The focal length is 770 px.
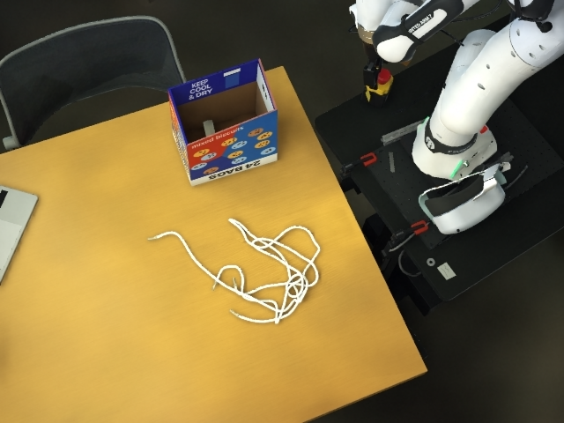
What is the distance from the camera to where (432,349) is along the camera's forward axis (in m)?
2.863

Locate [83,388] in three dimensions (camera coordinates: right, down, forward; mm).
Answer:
(-458, 407, 1773)

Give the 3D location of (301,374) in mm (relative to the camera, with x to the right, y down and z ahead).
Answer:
(47, 385, 1814)

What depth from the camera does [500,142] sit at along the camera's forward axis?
2046 millimetres

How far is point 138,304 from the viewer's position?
185.9 centimetres

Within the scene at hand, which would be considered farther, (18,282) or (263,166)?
(263,166)

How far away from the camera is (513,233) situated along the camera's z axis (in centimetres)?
195.3

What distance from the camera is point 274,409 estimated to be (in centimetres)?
177.9

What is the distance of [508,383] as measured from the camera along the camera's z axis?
2827 mm

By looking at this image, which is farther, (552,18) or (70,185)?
(70,185)

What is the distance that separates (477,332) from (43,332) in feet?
5.567

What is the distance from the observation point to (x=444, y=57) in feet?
7.083

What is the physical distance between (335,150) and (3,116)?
171.9 cm

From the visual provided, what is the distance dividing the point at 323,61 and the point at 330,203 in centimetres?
149.0

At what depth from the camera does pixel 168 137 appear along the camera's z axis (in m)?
2.042

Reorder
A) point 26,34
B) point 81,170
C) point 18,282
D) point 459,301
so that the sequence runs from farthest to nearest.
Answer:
point 26,34
point 459,301
point 81,170
point 18,282

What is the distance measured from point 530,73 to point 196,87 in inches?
30.91
